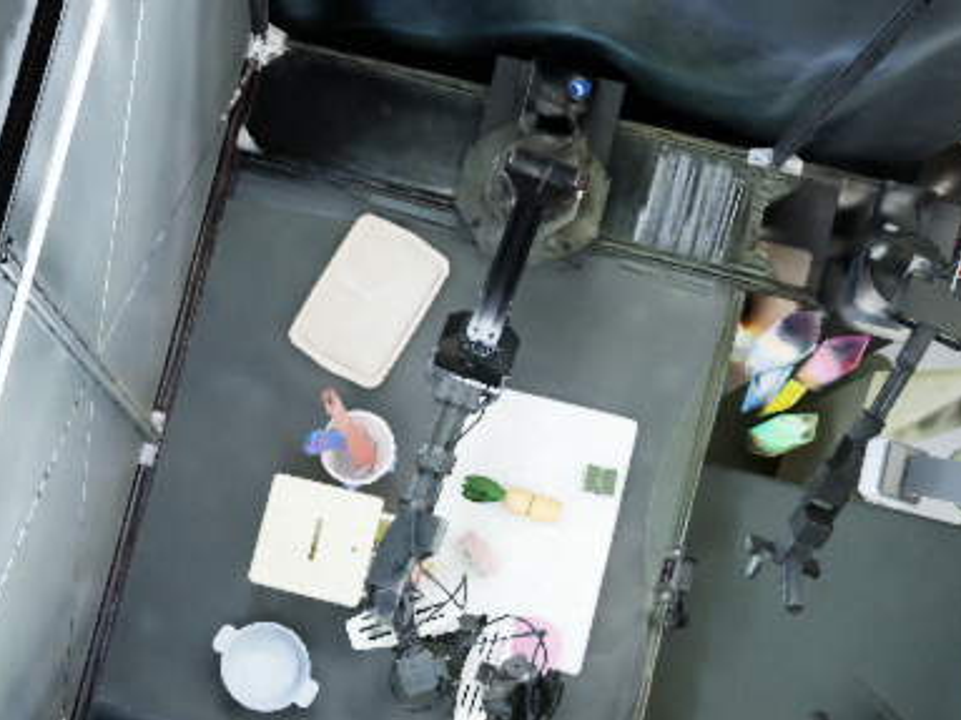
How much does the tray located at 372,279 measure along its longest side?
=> 0.23 m
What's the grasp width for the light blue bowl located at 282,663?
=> 0.12 m
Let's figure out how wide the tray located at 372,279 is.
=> 0.15 m
